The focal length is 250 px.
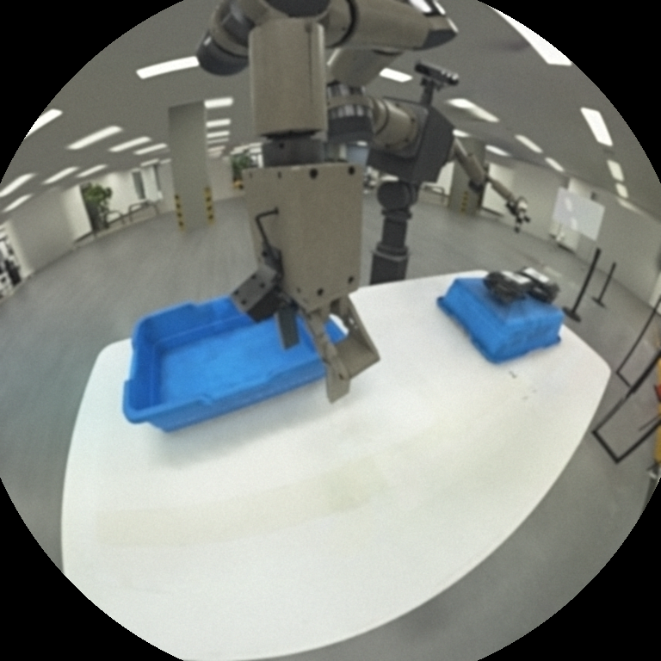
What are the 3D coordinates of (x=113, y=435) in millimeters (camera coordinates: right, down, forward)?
(-338, 163, 258)

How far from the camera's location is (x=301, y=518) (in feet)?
0.709

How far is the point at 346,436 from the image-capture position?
303 millimetres

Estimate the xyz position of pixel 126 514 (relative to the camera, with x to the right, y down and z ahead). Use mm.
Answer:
(-256, 230, 174)

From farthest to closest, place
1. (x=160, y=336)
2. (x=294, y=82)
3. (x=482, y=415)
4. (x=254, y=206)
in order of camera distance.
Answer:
(x=160, y=336), (x=482, y=415), (x=254, y=206), (x=294, y=82)

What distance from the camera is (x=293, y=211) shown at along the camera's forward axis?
0.367 ft

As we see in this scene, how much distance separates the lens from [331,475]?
10.24 inches

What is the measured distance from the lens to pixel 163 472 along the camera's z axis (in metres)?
0.236

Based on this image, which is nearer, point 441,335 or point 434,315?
point 441,335

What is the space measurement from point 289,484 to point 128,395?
0.756ft

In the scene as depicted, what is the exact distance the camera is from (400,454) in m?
0.281

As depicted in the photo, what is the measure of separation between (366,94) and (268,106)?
1.597ft

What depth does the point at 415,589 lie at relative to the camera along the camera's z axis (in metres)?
0.143

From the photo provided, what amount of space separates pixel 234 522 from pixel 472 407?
0.365 metres

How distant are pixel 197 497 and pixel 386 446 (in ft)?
0.807

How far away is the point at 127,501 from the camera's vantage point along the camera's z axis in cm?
18.9

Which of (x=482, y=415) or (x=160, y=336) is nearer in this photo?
(x=482, y=415)
